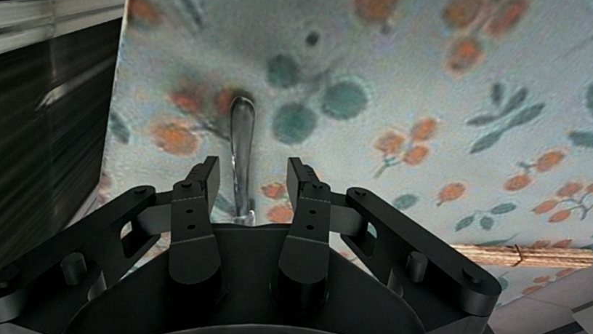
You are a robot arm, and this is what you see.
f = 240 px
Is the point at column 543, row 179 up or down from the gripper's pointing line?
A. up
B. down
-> B
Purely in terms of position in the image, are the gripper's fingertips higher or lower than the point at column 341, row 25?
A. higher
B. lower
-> B
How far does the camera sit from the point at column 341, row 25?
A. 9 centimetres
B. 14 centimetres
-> B
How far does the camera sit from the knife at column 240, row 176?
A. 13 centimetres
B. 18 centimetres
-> B
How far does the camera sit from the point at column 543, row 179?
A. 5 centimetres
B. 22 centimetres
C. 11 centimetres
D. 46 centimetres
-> B
